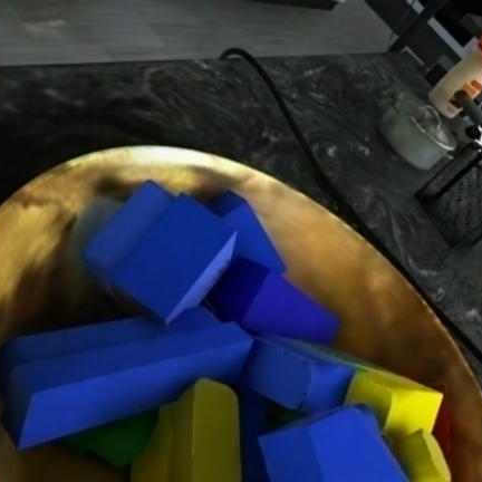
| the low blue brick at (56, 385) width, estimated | 4.8 cm. |
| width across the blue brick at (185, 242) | 7.4 cm. |
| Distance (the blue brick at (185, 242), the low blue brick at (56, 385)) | 10.5 cm. |
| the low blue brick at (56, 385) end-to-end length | 12.7 cm. |
